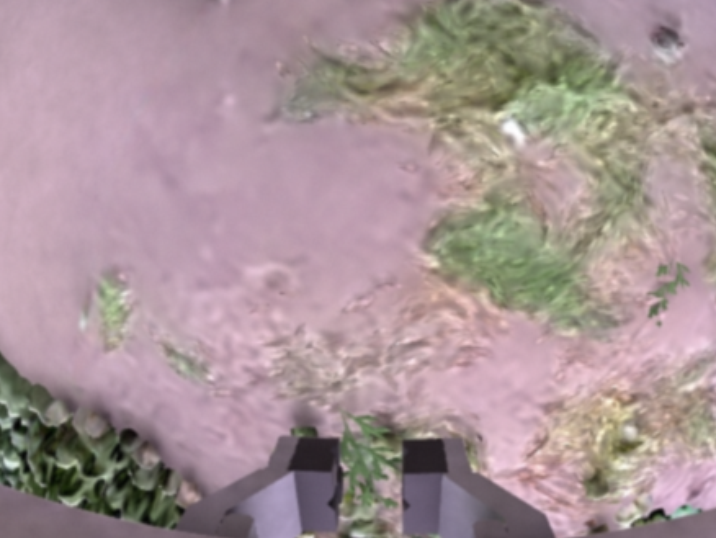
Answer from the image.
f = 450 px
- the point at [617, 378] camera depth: 0.16 m
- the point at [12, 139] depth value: 0.17 m
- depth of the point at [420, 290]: 0.16 m
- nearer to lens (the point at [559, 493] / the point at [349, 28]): The point at [349, 28]
